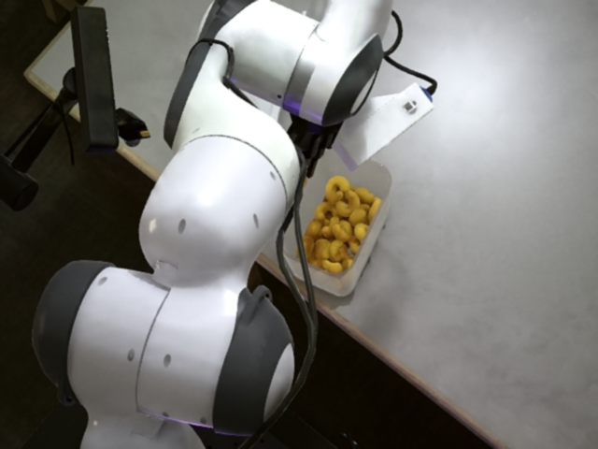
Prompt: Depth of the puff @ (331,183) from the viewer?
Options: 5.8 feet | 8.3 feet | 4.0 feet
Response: 5.8 feet

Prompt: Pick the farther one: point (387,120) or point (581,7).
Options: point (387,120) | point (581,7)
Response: point (581,7)

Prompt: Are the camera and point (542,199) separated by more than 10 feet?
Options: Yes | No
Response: No

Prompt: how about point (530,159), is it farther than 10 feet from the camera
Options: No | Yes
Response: No

